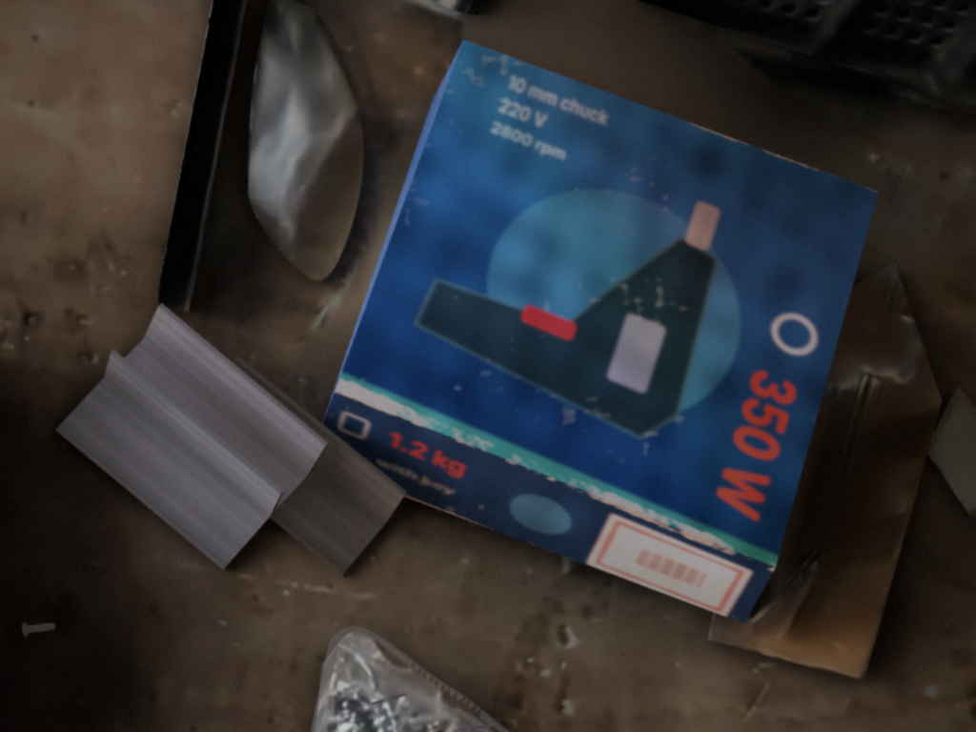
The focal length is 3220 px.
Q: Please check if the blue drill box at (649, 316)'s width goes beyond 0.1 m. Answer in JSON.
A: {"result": true}
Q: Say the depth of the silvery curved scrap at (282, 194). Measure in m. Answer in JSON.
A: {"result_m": 1.43}
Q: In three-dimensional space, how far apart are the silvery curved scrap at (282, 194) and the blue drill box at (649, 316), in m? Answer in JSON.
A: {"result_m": 0.17}
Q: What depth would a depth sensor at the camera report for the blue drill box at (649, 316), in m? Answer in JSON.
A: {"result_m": 1.40}
